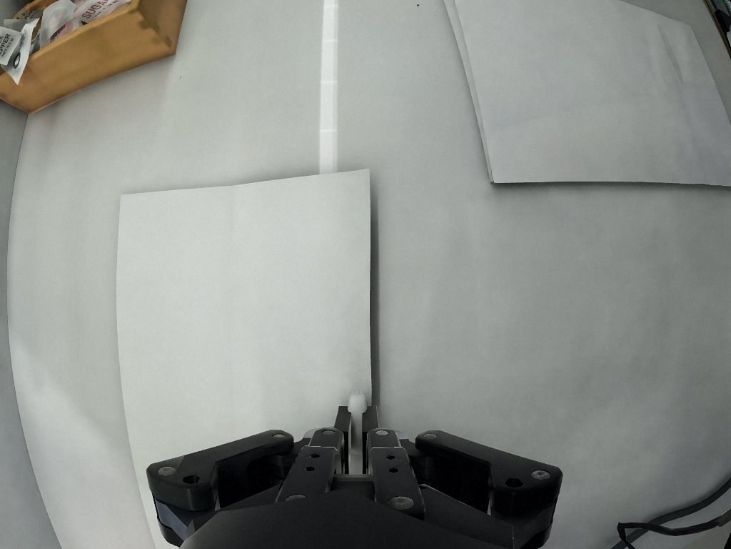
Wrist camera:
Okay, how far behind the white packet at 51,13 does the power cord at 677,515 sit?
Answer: 0.028 metres.
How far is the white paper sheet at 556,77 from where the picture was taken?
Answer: 0.205 metres.
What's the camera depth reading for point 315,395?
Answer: 0.186 metres.
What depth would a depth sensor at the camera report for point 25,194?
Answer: 0.215 metres.
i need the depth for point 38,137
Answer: 0.216 metres.
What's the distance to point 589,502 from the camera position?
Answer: 0.198 metres.
